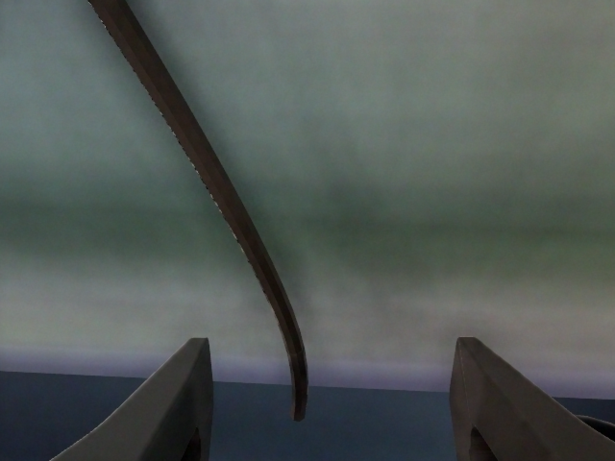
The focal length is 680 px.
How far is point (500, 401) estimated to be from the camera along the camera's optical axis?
88 mm

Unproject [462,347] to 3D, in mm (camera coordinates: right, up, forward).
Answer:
(25, -18, 107)

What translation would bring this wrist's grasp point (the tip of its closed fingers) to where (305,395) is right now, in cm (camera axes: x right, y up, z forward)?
(-0.5, -0.6, 0.4)

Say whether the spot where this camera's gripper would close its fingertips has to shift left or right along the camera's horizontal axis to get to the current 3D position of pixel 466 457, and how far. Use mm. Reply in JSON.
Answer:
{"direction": "right", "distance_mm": 20}

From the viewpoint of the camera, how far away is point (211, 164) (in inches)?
2.96

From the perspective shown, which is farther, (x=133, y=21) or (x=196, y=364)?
(x=196, y=364)

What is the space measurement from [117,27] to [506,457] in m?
0.07

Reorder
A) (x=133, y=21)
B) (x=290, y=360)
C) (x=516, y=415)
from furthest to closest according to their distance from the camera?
(x=290, y=360), (x=516, y=415), (x=133, y=21)

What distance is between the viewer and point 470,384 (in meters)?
0.10

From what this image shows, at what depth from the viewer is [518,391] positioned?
8.8 centimetres

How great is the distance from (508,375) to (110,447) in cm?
5.3

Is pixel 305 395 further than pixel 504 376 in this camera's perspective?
Yes

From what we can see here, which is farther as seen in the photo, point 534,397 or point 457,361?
point 457,361

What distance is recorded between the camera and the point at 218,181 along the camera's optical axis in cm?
7.7

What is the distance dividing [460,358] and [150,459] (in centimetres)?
5.4

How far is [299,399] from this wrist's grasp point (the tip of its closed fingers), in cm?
1.0

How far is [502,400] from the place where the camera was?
8.7 centimetres

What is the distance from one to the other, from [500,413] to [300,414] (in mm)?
45

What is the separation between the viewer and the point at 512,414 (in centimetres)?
8.3

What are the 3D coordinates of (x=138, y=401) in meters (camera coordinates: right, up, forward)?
(-0.021, -0.022, 0.085)

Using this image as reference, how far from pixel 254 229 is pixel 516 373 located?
42 mm

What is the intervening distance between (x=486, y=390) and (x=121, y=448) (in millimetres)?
49

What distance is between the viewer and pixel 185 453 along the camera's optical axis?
10.2 cm

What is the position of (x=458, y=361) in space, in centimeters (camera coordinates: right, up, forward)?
(2.5, -2.1, 11.0)

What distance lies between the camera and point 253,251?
0.09 m

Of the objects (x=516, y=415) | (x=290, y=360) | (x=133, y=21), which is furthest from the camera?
(x=290, y=360)
